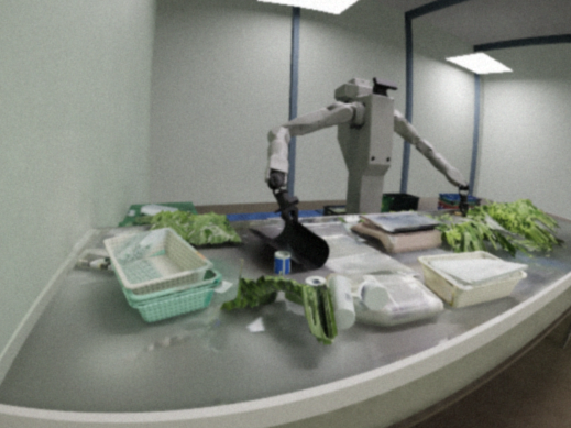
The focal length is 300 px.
more remote of the white plastic basket at (446, 289) and the curved black plate at (314, 248) - the curved black plate
more distant: the spot at pixel (123, 185) or the plastic baskets at (178, 275) - the spot at pixel (123, 185)
the white plastic basket at (446, 289) / the curved black plate at (314, 248) distance - 521mm
camera depth of the spot at pixel (118, 18) - 1534mm
the spot at pixel (377, 134)/the spot at pixel (11, 230) closer to camera - the spot at pixel (11, 230)
